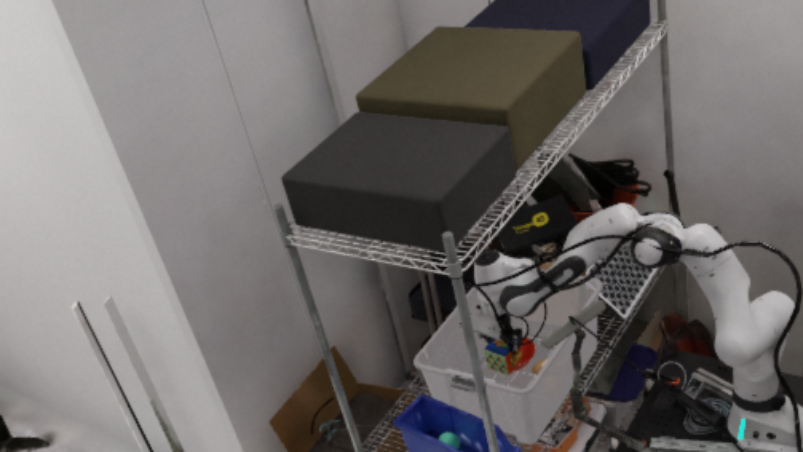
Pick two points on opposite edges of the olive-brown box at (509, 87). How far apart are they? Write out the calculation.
Actual size ~ 49.2 cm
Opposite edges: (410, 49), (569, 110)
Size in pixels = sqrt((569 - 410)**2 + (110 - 49)**2) = 170 px
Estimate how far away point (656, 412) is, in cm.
282.9
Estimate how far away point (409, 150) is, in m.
2.422
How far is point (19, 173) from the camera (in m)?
3.416
